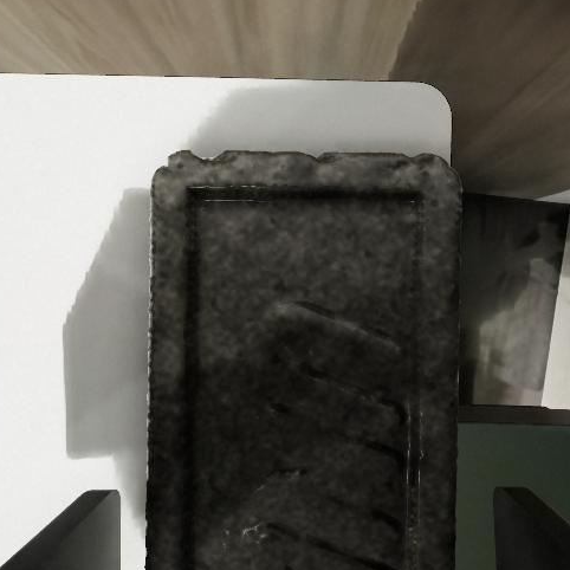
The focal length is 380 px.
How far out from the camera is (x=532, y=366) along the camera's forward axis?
2.838 ft

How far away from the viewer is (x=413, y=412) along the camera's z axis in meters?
0.059

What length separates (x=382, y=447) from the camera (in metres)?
0.059

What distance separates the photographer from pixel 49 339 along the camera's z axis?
92 millimetres

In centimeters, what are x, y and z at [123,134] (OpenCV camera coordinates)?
(-3.7, -3.5, 9.1)

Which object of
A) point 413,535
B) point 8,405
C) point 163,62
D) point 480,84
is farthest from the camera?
point 163,62

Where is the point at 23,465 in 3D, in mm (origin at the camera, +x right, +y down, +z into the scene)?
(-61, 43, 92)

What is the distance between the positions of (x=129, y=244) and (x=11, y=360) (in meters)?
0.039

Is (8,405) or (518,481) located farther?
(518,481)

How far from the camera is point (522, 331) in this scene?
2.829 feet

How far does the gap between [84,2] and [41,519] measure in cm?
39.7

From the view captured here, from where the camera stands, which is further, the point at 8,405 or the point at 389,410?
the point at 8,405

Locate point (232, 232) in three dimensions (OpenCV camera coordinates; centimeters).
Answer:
(-0.8, -0.8, 6.1)

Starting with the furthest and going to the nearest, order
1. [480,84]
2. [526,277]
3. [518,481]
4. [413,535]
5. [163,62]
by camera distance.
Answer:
1. [526,277]
2. [163,62]
3. [480,84]
4. [518,481]
5. [413,535]

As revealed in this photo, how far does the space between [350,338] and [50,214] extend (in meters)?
0.077

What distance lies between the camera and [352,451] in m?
0.059

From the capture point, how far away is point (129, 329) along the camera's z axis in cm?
9.1

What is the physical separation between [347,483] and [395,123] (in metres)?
0.076

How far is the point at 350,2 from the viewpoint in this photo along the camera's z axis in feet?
0.945

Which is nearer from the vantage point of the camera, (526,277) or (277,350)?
(277,350)

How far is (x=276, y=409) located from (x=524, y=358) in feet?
3.297

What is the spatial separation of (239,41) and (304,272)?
1.242ft

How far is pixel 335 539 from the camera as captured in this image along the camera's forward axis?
60 millimetres
